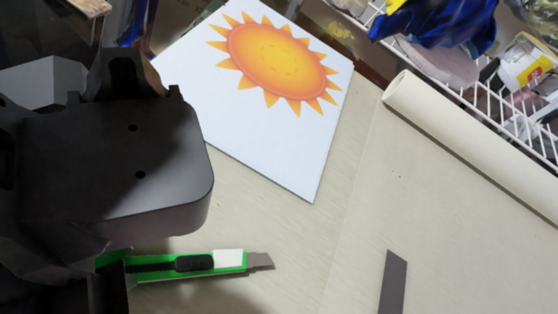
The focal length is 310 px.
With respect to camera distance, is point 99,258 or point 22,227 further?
point 99,258

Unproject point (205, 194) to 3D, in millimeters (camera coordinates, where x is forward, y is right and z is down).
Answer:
(107, -25, 13)

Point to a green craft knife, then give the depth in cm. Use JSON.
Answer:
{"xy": [191, 265], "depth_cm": 22.3}

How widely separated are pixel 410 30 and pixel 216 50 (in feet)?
0.98

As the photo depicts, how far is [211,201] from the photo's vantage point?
0.27 meters

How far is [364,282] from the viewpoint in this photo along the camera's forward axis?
291mm

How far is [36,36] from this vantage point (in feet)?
2.63

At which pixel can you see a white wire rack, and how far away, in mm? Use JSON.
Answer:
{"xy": [514, 110], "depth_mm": 580}

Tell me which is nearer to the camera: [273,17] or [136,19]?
[273,17]

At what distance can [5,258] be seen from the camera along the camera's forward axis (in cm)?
8.7

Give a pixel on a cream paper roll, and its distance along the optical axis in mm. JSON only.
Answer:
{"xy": [428, 108], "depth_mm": 464}

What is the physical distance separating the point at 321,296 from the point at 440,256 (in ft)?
0.57

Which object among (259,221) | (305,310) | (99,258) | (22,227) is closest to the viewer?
(22,227)

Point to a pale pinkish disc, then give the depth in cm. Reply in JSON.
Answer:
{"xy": [443, 59], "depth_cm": 50.5}

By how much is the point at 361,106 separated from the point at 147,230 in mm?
409

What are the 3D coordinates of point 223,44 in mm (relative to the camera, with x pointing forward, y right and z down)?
(398, -71, -144)

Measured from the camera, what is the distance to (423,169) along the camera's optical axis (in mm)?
443

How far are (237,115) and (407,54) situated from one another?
32.7 centimetres

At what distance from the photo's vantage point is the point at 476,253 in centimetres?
38.8

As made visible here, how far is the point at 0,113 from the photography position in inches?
3.77

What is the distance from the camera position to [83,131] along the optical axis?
108 mm
